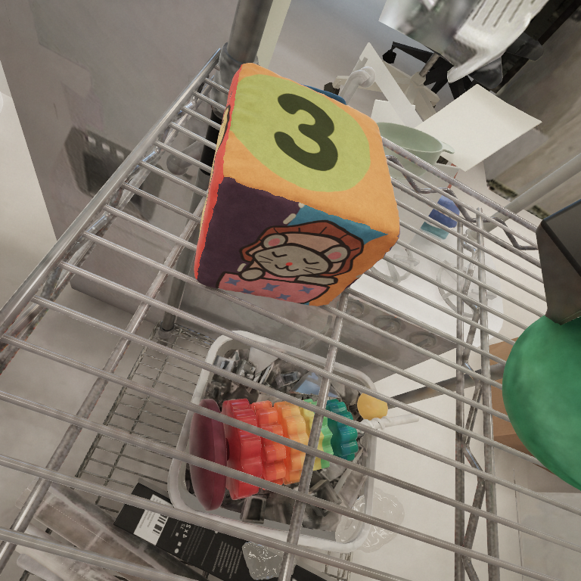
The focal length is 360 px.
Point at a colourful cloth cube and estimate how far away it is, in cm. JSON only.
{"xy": [272, 191], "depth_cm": 13.1}
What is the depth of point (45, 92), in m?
0.42
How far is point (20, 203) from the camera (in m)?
0.90
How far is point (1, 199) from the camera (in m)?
0.89
